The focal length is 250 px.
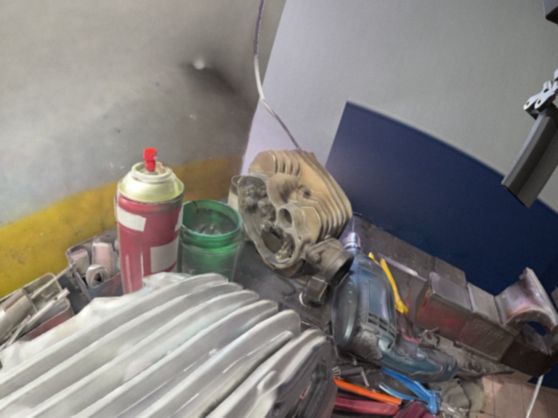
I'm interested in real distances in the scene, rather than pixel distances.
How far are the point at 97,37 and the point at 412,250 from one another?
70.7 cm

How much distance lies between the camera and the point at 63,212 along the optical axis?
0.234m

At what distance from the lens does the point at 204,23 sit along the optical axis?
0.283 meters

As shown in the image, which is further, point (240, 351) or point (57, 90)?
point (57, 90)

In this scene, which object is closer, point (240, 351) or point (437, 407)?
point (240, 351)

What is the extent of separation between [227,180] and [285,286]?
0.879 feet

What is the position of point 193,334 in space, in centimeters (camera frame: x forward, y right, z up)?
(9.0, -3.4, -5.0)

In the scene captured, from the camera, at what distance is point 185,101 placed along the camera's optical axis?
1.104ft

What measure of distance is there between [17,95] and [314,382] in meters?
0.326

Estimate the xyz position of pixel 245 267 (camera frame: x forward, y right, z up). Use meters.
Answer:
(0.384, -0.051, -0.090)

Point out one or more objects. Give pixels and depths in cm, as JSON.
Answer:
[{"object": "teal electric drill", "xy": [364, 301], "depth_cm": 28.3}, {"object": "red spray can", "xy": [151, 212], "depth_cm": 16.8}, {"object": "bench vice", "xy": [484, 320], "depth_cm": 26.1}]

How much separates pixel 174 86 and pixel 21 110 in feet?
0.678

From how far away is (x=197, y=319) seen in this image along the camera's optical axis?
3.61 inches

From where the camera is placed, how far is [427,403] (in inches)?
8.03

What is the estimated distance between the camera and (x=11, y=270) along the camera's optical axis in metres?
0.179

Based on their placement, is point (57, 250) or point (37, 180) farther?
point (57, 250)

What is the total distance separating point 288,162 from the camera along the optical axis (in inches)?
13.62

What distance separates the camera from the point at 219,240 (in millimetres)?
250
